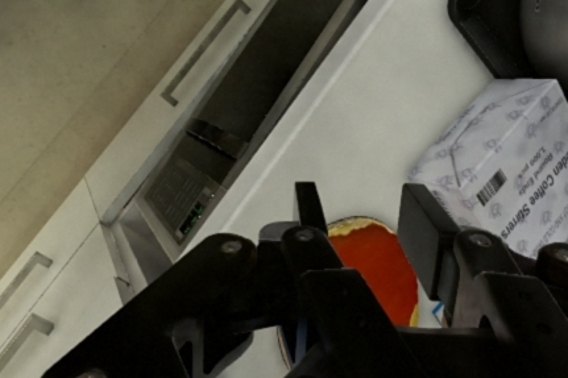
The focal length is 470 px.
- side offset from the gripper to the spot at <460, 103> (centimetres; count right as positive): 16.3
- the spot at <460, 103> approach-axis distance ahead of gripper (centimetres): 31.3
